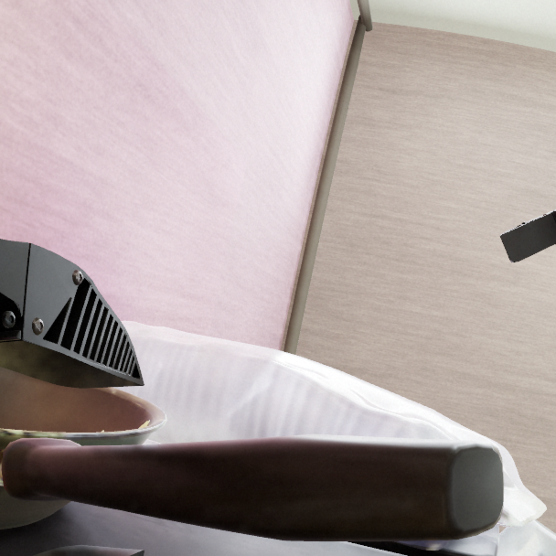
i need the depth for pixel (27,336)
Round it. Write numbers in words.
Thirteen centimetres.
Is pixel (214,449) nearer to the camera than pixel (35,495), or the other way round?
Pixel (214,449).
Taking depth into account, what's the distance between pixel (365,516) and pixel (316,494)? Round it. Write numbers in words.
One centimetre.
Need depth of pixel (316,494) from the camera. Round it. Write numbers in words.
Ten centimetres.
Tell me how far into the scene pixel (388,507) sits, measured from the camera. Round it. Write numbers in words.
Nine centimetres.
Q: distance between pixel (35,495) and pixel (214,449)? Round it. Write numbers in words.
Ten centimetres.
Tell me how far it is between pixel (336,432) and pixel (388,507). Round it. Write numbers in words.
Thirty-six centimetres.
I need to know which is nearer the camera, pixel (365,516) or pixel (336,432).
Pixel (365,516).
